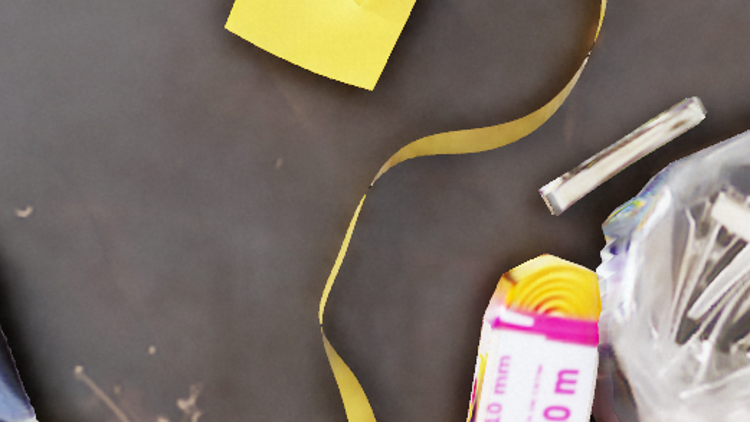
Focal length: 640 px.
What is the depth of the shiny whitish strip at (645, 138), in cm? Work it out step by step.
Real size ≈ 4.7 cm
Endpoints: (547, 203), (701, 102)
Apparent size = √((701 - 547)² + (203 - 102)²) = 184 px
Depth = focal length · real size / apparent size = 640 · 4.7 / 184 = 16.3 cm
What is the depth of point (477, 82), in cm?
16.1
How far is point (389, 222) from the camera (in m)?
0.17
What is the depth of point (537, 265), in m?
0.17
